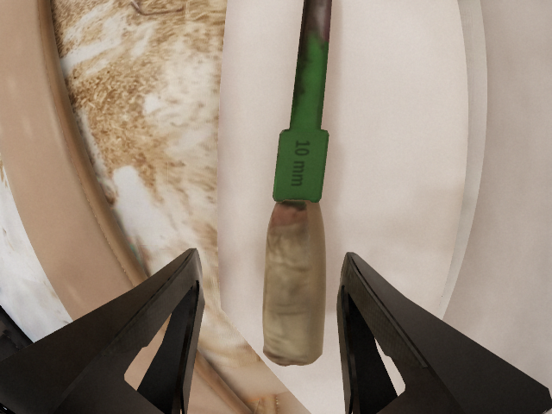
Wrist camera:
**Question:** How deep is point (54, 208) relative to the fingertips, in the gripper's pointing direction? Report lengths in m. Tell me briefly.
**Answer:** About 0.066 m along the axis.

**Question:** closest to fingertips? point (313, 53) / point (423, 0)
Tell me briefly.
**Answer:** Should be point (313, 53).

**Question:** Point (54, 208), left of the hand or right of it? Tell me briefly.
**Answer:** Left for point (54, 208).

